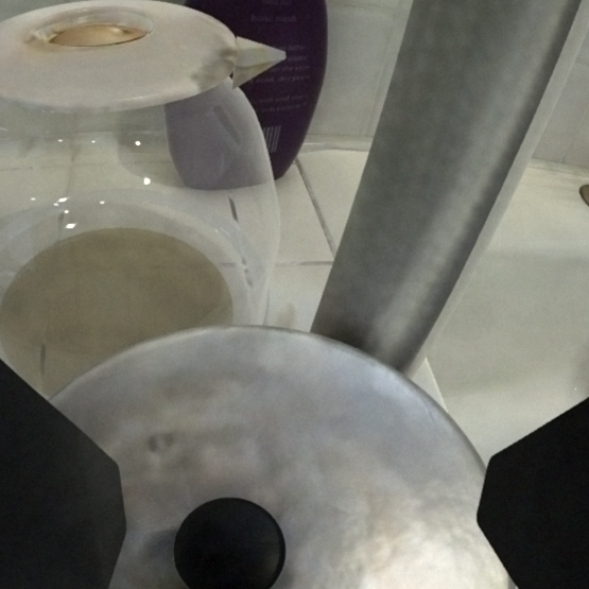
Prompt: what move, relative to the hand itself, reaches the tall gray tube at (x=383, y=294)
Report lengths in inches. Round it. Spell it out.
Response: right by one inch, then up by zero inches, then forward by four inches

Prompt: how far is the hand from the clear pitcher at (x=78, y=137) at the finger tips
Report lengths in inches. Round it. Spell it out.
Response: five inches

